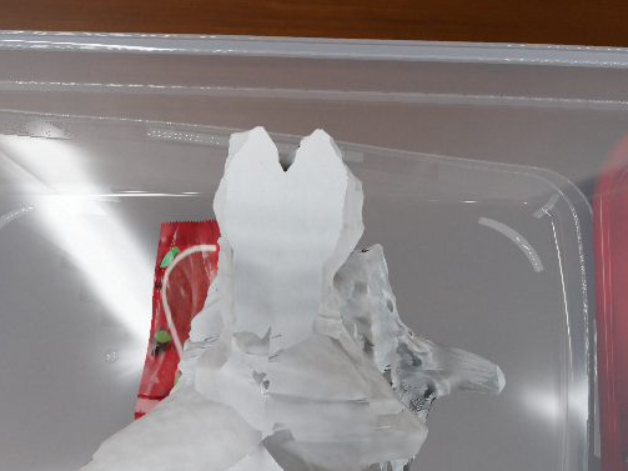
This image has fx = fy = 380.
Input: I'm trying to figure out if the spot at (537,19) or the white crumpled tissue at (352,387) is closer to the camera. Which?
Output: white crumpled tissue at (352,387)
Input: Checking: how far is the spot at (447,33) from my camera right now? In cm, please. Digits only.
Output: 20.7
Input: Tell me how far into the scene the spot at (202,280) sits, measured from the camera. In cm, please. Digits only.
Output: 17.1
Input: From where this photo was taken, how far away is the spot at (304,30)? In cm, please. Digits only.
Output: 19.9
